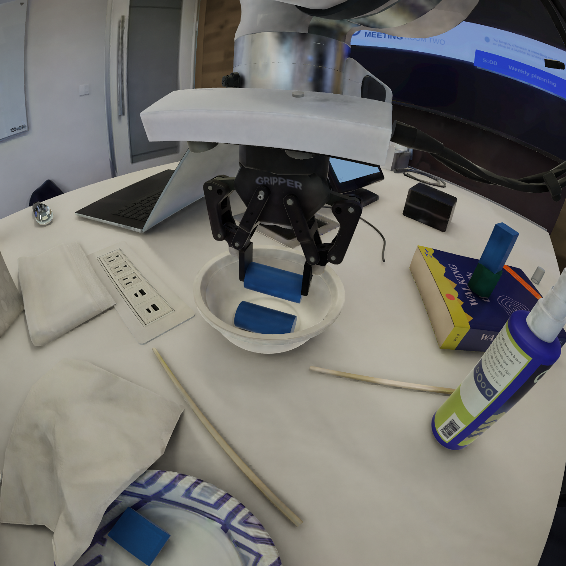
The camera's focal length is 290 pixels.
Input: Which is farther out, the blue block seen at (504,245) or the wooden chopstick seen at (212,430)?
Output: Out of the blue block seen at (504,245) and the wooden chopstick seen at (212,430), the one further from the camera is the blue block.
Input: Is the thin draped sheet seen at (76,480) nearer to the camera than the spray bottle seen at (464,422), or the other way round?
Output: Looking at the spray bottle seen at (464,422) and the thin draped sheet seen at (76,480), the camera sits closer to the thin draped sheet.
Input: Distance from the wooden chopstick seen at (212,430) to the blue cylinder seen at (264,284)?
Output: As the crow flies, the blue cylinder seen at (264,284) to the wooden chopstick seen at (212,430) is 0.147 m.
